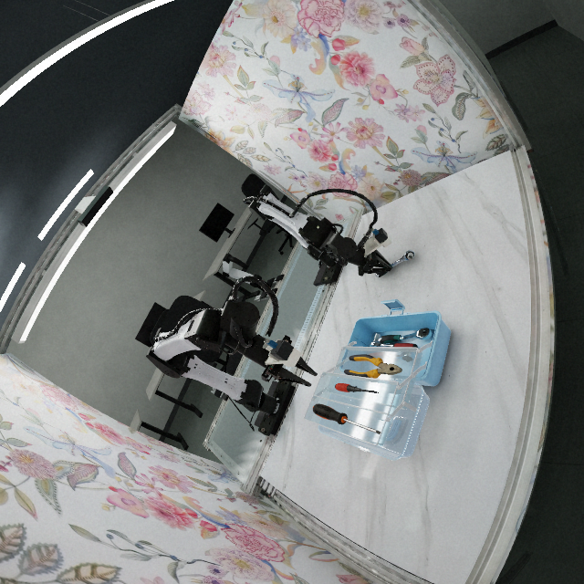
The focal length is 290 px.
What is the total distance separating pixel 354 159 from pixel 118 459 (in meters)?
1.28

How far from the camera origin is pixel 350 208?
132.4 cm

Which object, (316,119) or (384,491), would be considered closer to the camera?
(384,491)

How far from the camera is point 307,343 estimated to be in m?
1.05

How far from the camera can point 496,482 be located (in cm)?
33.0

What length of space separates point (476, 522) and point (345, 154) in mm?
1197

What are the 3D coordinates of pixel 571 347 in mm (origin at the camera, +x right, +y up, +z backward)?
(1152, -227, -804)

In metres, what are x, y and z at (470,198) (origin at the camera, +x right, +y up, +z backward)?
(0.533, 0.279, -0.736)

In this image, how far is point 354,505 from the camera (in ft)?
1.70

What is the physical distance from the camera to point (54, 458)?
377 millimetres

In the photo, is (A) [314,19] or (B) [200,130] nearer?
(A) [314,19]

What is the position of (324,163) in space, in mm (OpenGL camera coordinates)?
(136, 539, -1150)

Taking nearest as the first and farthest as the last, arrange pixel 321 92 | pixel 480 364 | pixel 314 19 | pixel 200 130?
pixel 480 364, pixel 314 19, pixel 321 92, pixel 200 130

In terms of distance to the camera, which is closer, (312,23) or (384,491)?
(384,491)

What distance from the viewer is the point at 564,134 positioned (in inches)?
45.78

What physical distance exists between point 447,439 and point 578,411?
2.703 ft

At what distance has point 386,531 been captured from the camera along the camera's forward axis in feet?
1.38

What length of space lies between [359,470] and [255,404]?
39.4 cm

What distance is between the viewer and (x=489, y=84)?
54.2cm

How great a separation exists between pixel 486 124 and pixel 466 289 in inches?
22.38

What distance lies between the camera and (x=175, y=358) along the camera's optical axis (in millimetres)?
763

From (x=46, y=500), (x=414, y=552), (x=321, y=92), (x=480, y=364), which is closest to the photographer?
(x=46, y=500)

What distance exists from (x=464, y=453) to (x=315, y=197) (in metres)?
1.23
